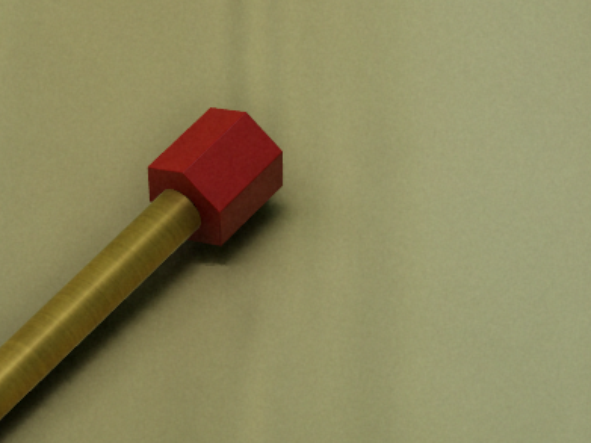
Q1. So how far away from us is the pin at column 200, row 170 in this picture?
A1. 485 mm.

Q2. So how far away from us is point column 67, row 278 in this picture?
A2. 492 mm.

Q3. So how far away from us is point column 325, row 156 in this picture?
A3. 512 mm.

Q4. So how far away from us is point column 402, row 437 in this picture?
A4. 474 mm.

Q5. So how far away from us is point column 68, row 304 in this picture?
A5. 474 mm.

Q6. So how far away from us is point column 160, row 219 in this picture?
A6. 484 mm.

